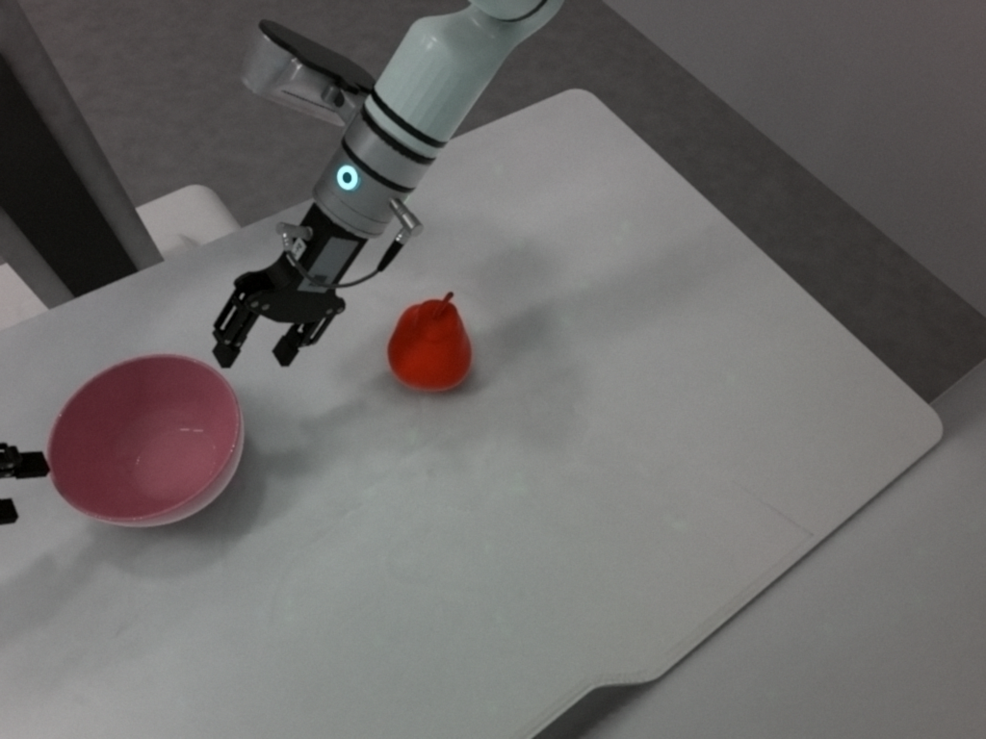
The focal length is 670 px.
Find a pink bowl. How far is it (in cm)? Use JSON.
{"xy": [180, 406], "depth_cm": 60.2}
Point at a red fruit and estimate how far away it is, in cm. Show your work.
Position in the image: (427, 365)
Edge pixels: (412, 305), (442, 389)
Size in pixels = sqrt((442 - 412)**2 + (389 - 305)**2) = 89 px
True size ~ 8.3 cm
Depth = focal length * true size / size in pixels = 670 * 8.3 / 89 = 62.5 cm
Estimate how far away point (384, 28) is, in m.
2.112
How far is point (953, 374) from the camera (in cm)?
160.4
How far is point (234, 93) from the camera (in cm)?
191.9
